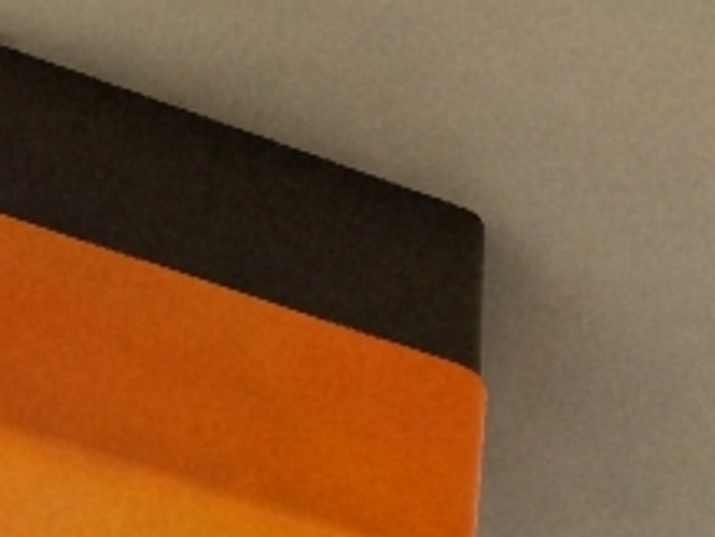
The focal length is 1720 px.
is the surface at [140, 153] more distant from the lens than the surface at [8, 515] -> yes
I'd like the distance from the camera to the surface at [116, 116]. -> Somewhere near 204 millimeters.
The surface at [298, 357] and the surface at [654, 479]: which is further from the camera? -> The surface at [654, 479] is farther.
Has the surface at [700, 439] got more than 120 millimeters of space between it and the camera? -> yes
